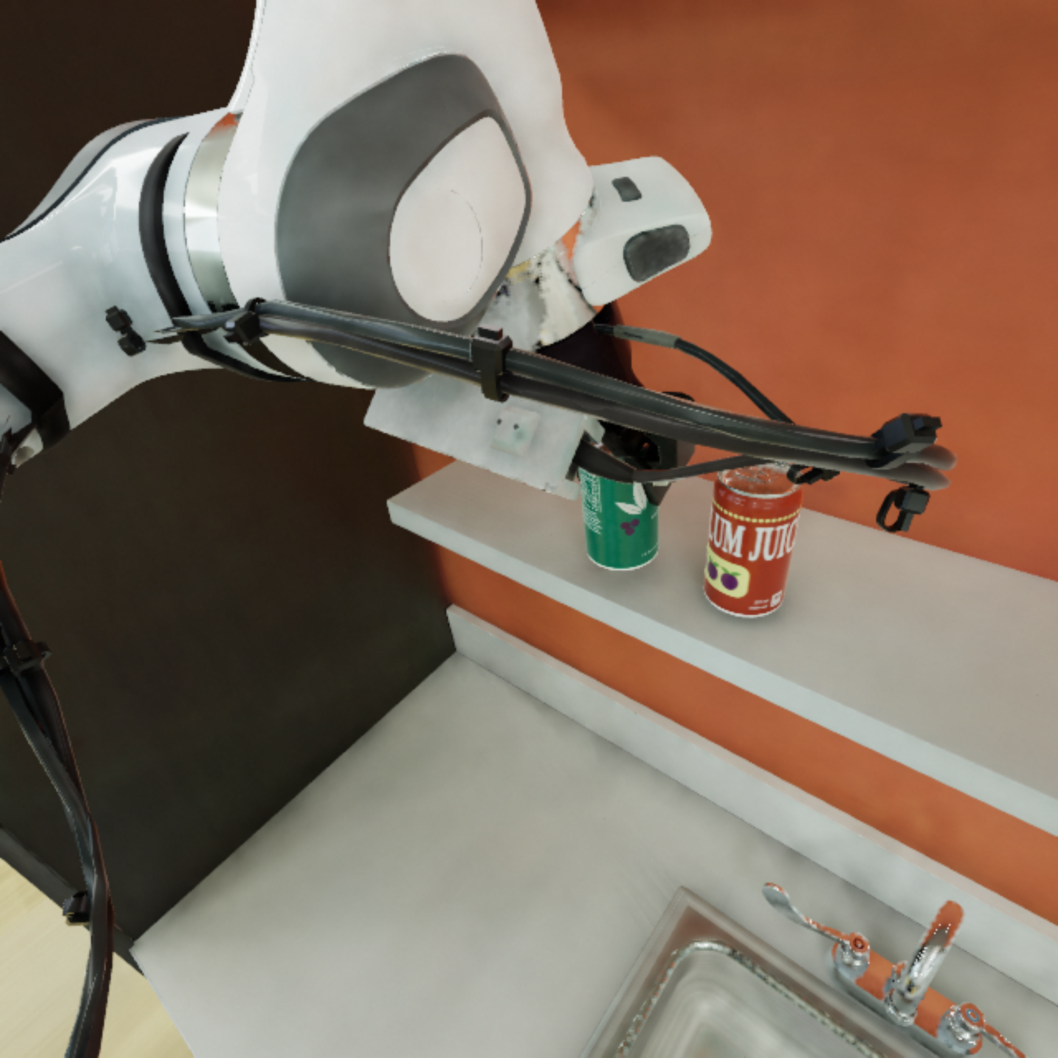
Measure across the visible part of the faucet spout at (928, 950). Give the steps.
True size ≈ 11.1 cm
Edge pixels: (893, 1021), (953, 901)
Size in pixels = √((953 - 893)² + (1021 - 901)²) = 134 px
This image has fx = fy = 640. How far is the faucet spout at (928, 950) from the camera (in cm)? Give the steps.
Distance = focal length · true size / size in pixels = 640 · 11.1 / 134 = 53.0 cm
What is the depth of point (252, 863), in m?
0.888
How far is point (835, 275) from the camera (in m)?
0.454
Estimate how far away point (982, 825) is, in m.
0.628
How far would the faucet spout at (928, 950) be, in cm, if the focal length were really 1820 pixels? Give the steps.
Distance = focal length · true size / size in pixels = 1820 · 11.1 / 134 = 150.8 cm
